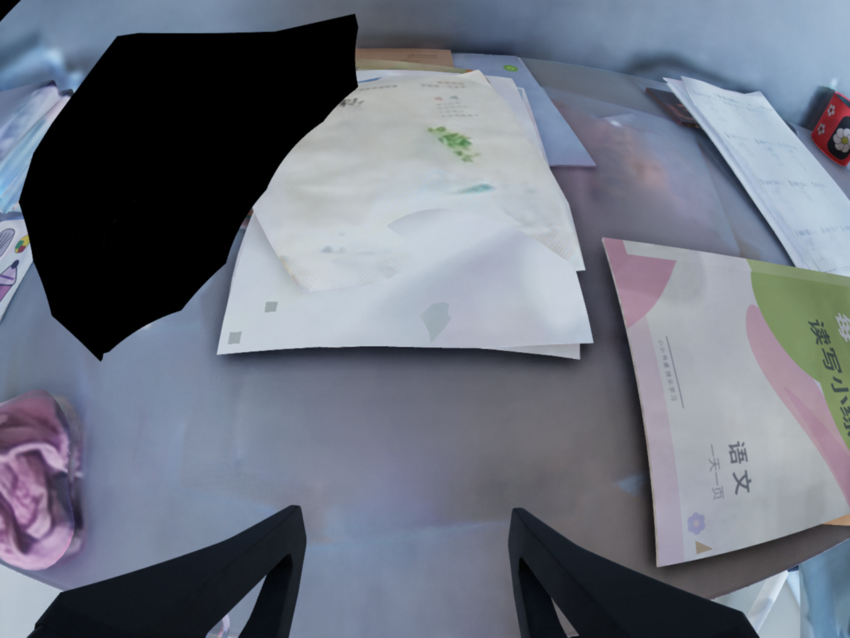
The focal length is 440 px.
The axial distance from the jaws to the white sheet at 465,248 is 16.2 centimeters.
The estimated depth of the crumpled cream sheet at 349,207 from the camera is 27.0 centimeters.
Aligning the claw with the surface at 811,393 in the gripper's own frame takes 26.9 centimeters to the right and 1.6 centimeters down.
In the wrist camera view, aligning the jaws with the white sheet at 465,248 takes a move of 2.9 centimeters to the right and 6.4 centimeters up.
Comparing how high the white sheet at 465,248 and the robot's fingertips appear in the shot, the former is higher.
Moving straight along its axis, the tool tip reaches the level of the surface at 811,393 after 10.0 centimeters.
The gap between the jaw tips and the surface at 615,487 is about 14.1 centimeters.
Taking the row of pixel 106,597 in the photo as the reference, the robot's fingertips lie above it.
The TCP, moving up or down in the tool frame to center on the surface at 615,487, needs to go 5.0 centimeters down.
